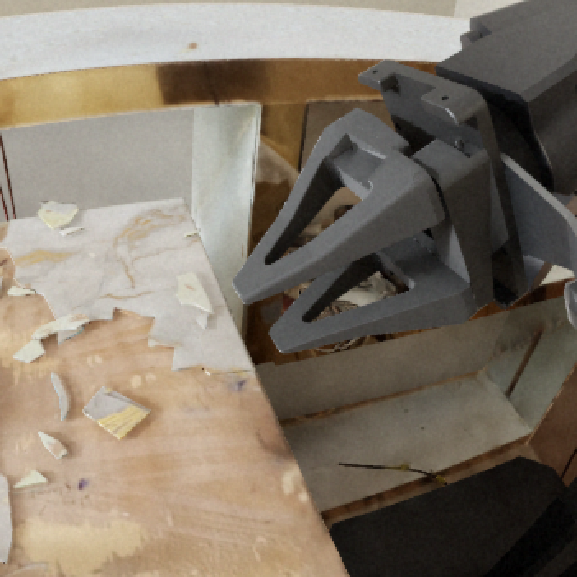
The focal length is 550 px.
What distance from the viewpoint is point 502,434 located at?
146.5 cm

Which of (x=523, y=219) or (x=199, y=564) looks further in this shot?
(x=199, y=564)

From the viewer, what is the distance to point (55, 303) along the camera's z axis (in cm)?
42.6

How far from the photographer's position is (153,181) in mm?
898

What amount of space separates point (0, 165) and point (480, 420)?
1368mm

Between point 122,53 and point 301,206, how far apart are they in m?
0.396

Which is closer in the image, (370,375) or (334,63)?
(334,63)

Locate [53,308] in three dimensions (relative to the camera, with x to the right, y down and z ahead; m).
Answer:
(-0.190, 0.016, 0.421)

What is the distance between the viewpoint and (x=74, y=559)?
26.8cm

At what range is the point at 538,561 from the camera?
2.475 ft

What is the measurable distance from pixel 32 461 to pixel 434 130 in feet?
0.979

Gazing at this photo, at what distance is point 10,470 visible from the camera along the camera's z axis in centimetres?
30.5

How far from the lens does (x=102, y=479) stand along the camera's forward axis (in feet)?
1.025

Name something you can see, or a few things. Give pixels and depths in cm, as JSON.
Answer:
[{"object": "grey yellow fragment", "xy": [106, 408], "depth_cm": 35.2}]

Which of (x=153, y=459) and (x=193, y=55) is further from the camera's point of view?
(x=193, y=55)

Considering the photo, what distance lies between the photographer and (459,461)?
54.61 inches

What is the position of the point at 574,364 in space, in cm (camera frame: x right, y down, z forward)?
(73.8, 19.8, 129.3)

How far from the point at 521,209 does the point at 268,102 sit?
0.414m
